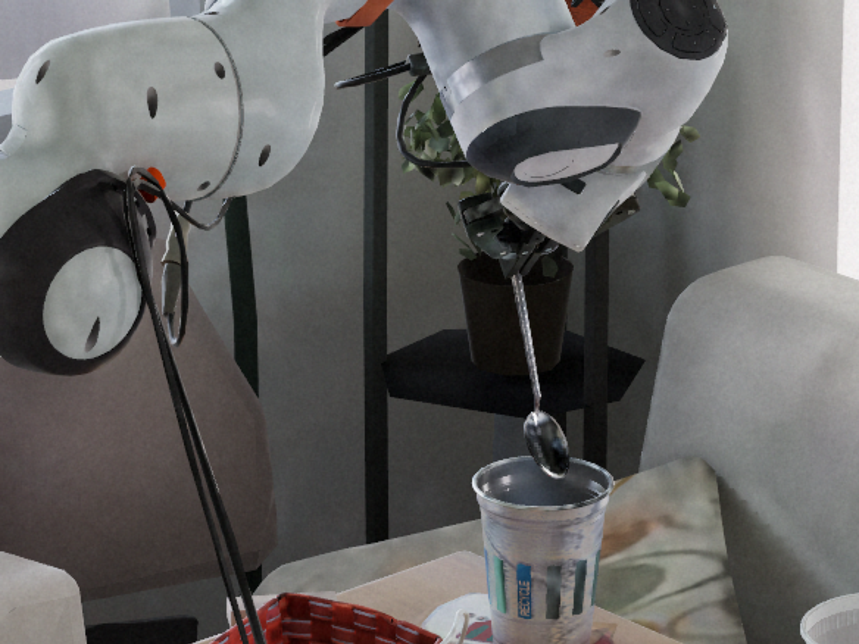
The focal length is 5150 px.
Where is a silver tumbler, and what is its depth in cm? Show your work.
Pixel: (561, 524)
Edges: (485, 559), (599, 559)
Span in the image = 599 − 485 = 114 px
True span ≈ 7.9 cm
Depth = focal length × true span / span in the image = 5150 × 7.9 / 114 = 356.9 cm
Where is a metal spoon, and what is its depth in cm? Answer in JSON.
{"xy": [544, 427], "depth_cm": 352.5}
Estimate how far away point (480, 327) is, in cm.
496.7
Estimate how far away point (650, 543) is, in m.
4.665
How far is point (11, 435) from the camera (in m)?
4.736
